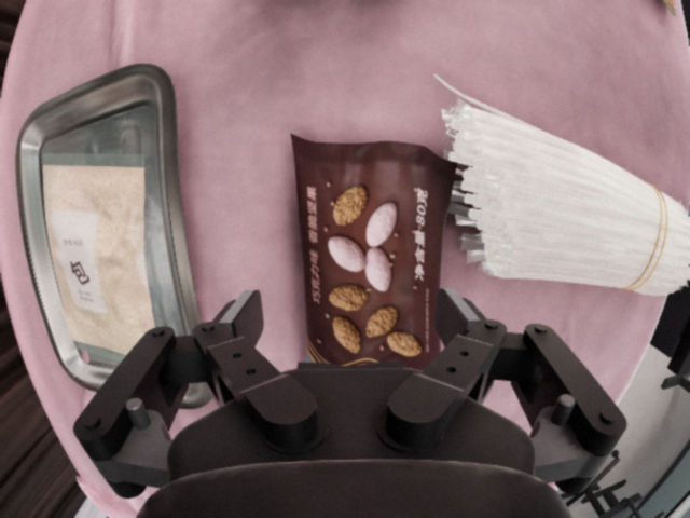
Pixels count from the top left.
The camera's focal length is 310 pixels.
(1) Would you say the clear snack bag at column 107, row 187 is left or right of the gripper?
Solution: left
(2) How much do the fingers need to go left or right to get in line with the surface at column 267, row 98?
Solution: left by 49 mm
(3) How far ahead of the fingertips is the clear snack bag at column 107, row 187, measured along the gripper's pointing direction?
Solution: approx. 30 mm
